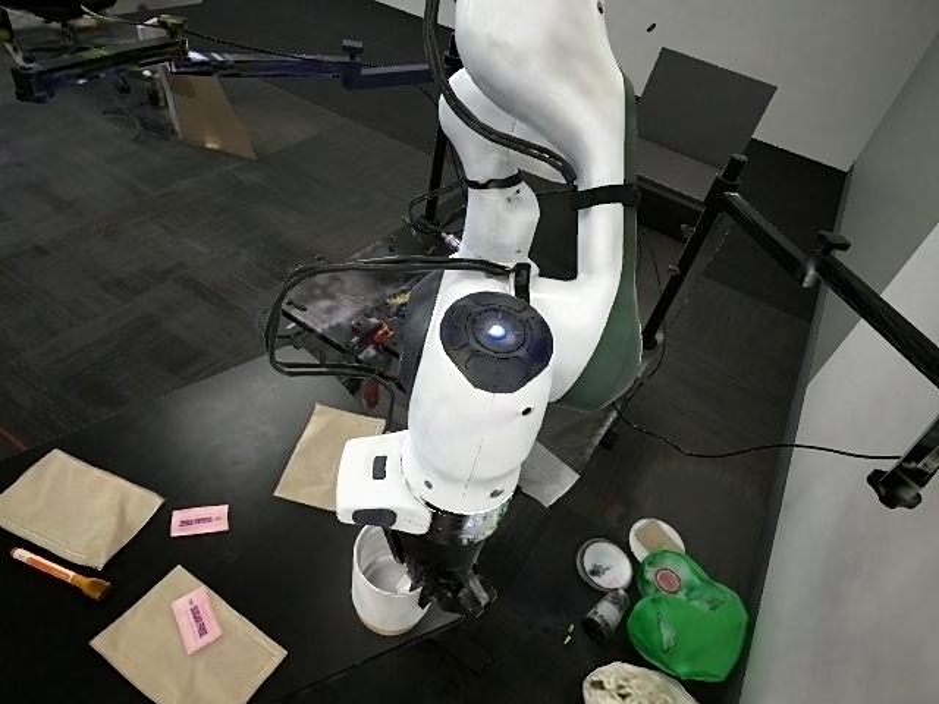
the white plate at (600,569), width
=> The real-world width of the white plate at (600,569) is close to 14.7 cm.
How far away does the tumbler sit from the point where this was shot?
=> Relative to the camera, the tumbler sits at a depth of 171.4 cm.
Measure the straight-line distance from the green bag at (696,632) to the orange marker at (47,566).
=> The distance from the green bag at (696,632) to the orange marker at (47,566) is 153.7 cm.
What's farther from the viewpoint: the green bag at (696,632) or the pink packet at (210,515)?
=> Between the green bag at (696,632) and the pink packet at (210,515), the greater distance from the camera belongs to the green bag.
